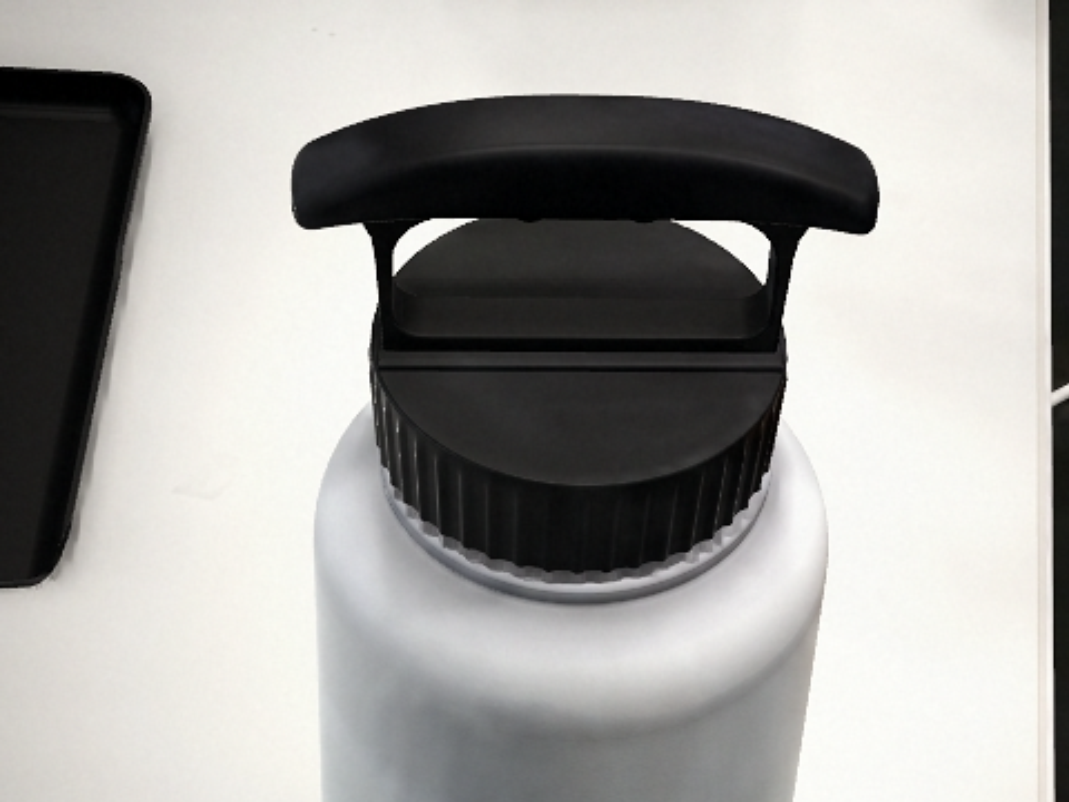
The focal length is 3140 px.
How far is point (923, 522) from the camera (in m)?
0.83
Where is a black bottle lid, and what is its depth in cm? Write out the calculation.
Location: (553, 444)
Edges: (585, 93), (585, 572)
Span in pixels = 572 − 93 = 479 px
Real span ≈ 7.8 cm
Depth = focal length × real span / span in pixels = 3140 × 7.8 / 479 = 51.1 cm
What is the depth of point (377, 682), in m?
0.53
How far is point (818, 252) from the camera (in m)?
0.90
